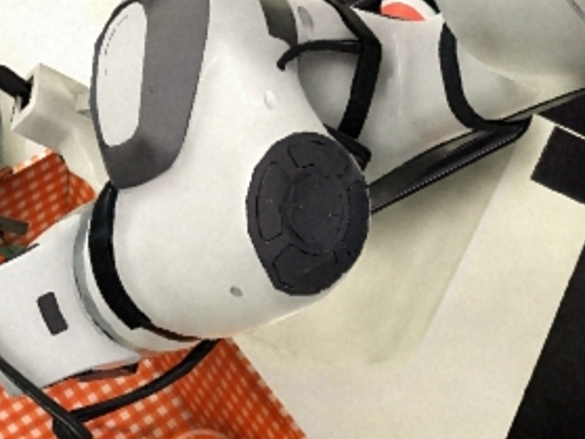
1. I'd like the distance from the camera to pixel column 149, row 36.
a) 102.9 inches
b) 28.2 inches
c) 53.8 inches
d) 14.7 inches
b) 28.2 inches
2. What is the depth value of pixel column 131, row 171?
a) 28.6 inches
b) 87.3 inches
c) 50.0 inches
a) 28.6 inches
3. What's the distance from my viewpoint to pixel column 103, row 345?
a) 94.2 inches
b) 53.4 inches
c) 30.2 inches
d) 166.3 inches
c) 30.2 inches
